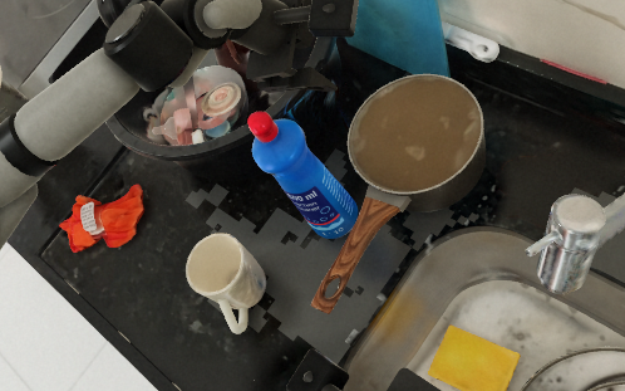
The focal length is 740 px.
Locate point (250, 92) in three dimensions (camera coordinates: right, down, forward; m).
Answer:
(-0.101, -0.167, 1.187)

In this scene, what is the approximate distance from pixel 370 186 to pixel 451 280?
22.1 centimetres

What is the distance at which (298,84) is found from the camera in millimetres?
767

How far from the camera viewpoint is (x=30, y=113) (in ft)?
2.202

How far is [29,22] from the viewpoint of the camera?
1.389 metres

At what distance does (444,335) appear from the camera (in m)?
1.065

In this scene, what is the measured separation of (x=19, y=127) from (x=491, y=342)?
0.686 meters

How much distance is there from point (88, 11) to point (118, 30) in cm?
78.6

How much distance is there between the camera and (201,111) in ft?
3.917

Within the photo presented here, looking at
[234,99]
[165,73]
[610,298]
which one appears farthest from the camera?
[234,99]

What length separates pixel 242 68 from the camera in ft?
3.794

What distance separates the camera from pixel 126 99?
671 mm

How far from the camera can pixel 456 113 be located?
93.6 centimetres

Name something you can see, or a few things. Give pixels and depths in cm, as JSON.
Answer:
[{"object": "chrome tap spout", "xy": [570, 260], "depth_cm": 51.5}, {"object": "yellow sponge", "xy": [475, 356], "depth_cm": 103.7}, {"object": "saucepan", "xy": [417, 120], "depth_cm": 95.3}]

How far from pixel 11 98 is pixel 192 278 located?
0.471m

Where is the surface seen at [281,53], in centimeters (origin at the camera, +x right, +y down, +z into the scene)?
(-3.2, -14.5, 75.1)

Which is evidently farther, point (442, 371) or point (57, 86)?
point (442, 371)

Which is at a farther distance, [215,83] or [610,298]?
[215,83]
